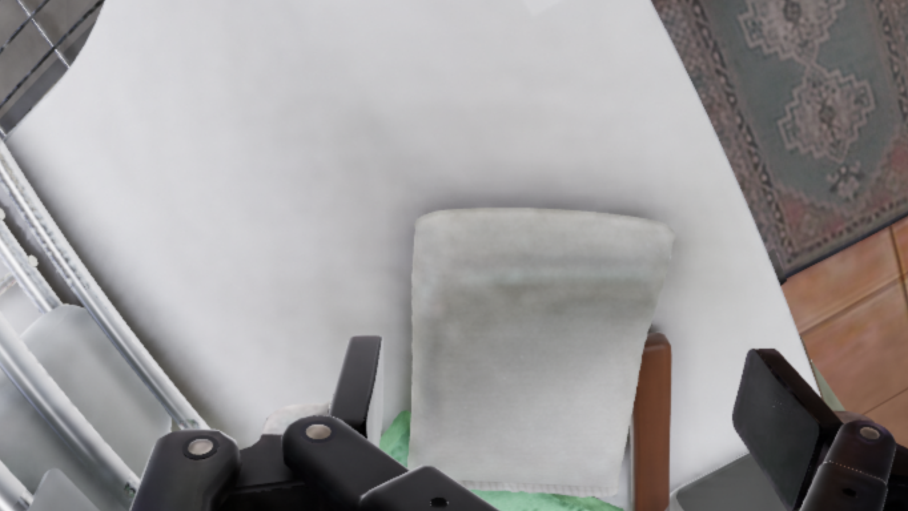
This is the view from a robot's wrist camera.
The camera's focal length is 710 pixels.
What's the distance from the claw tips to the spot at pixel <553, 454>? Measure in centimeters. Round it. Approximately 7 cm.
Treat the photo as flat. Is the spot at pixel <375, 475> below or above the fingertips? Below.
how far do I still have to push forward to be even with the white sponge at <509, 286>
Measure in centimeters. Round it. Approximately 3 cm.
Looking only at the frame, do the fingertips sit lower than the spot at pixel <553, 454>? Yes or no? No.
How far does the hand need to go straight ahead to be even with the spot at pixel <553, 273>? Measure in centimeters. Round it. Approximately 3 cm.
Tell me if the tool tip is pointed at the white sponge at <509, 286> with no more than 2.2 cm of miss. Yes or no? Yes.
